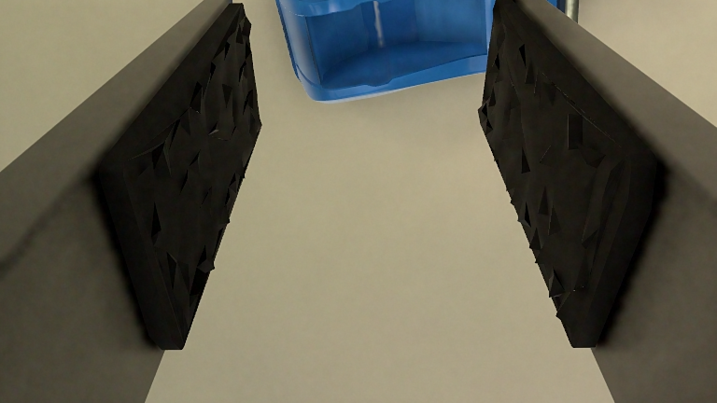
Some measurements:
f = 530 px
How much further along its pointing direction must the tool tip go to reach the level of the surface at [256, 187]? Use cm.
12.4 centimeters more.
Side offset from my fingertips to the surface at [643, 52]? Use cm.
Around 11.1 centimeters to the right.
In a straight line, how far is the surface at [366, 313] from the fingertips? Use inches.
It's 8.9 inches.
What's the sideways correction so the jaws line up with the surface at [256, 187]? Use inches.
Something like 2.0 inches to the left.
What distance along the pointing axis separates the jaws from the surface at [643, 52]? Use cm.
Roughly 12.2 centimeters.
